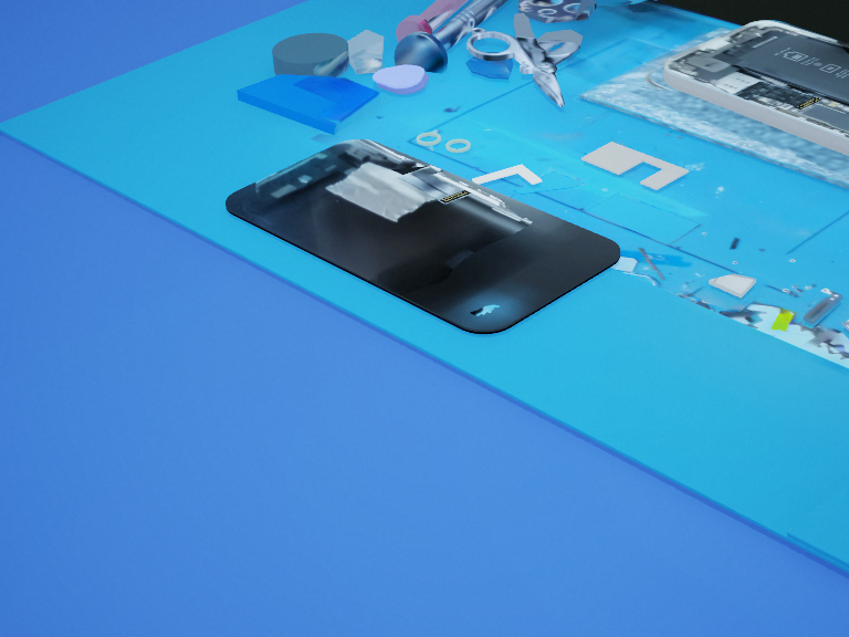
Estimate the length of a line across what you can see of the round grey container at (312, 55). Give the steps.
True span ≈ 3.4 cm
Endpoints: (271, 55), (349, 55)
Span in the image = 349 − 271 = 78 px
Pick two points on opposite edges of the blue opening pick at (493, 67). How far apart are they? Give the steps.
True span ≈ 2.0 cm
Endpoints: (467, 67), (511, 68)
Span in the image = √((511 − 467)² + (68 − 67)²) = 44 px
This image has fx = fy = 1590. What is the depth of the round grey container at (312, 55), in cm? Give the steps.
Depth = focal length × true span / span in the image = 1590 × 3.4 / 78 = 69.3 cm
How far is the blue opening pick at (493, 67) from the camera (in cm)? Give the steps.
Depth = focal length × true span / span in the image = 1590 × 2.0 / 44 = 72.3 cm
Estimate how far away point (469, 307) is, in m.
0.53
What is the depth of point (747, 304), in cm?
52.8
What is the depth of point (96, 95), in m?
0.70
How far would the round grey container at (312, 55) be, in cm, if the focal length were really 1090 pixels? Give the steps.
Depth = focal length × true span / span in the image = 1090 × 3.4 / 78 = 47.5 cm
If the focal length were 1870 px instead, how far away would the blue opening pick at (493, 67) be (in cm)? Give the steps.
Depth = focal length × true span / span in the image = 1870 × 2.0 / 44 = 85.0 cm
